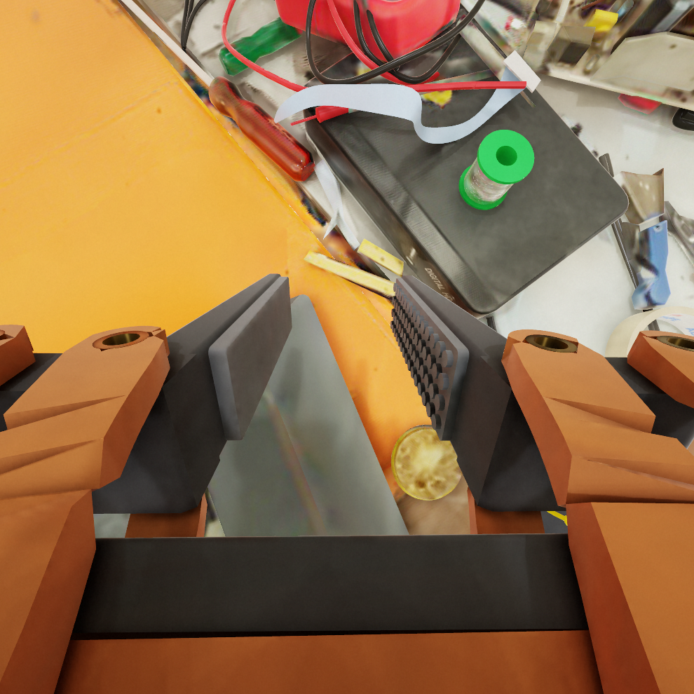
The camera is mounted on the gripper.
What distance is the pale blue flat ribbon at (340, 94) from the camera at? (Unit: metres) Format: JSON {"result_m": 0.165}
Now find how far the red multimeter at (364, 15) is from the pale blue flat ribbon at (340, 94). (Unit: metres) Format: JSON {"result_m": 0.072}
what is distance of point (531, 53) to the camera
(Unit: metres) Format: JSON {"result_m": 0.247}
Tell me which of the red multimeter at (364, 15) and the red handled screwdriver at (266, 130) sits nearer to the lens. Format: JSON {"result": "red multimeter"}
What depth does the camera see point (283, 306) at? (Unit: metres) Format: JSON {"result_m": 0.096}
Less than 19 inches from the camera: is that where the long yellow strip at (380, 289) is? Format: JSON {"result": true}
